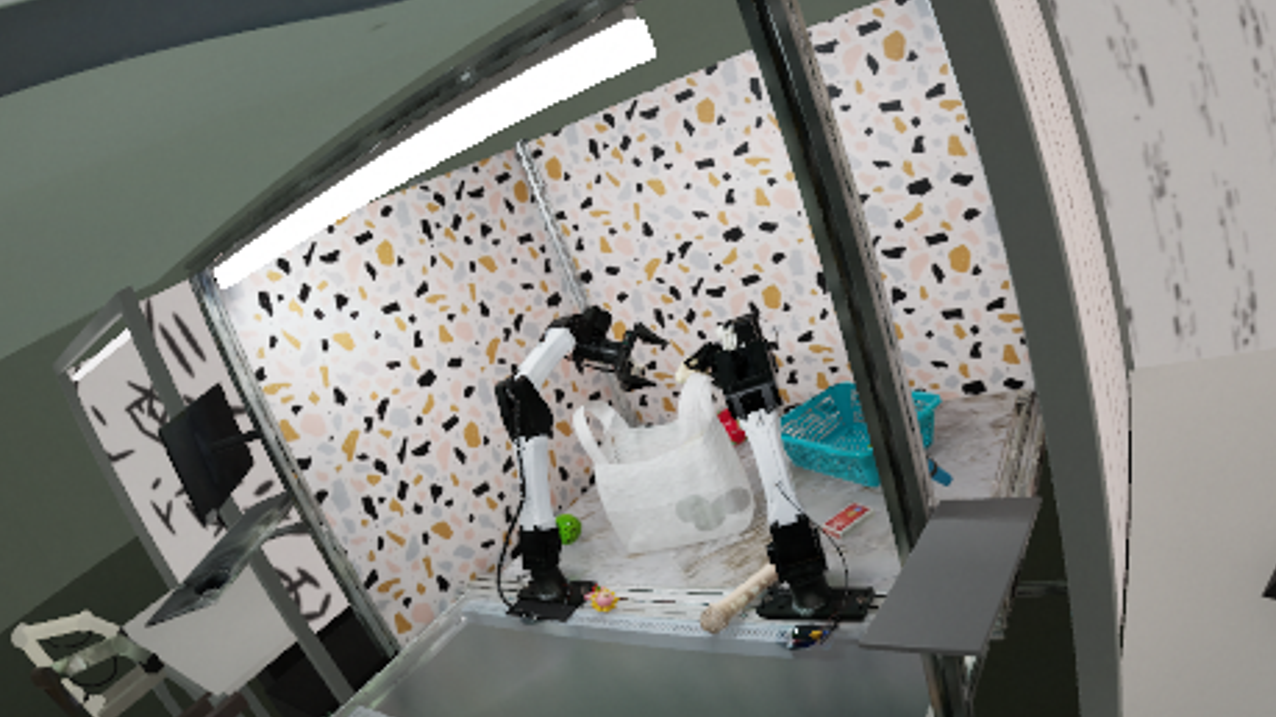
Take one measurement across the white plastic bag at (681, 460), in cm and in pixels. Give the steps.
True size: about 29.1 cm
Edge pixels: (597, 490), (730, 443)
Size in the image = sqrt((730 - 597)^2 + (490 - 443)^2) = 141 px
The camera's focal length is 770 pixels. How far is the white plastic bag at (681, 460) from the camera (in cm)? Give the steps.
Distance from the camera = focal length * true size / size in the image = 770 * 29.1 / 141 = 158.9 cm
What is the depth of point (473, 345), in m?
1.929
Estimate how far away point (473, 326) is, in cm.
193.7
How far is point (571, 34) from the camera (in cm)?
70.6
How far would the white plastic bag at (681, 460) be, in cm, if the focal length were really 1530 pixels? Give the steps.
Distance from the camera = focal length * true size / size in the image = 1530 * 29.1 / 141 = 315.8 cm
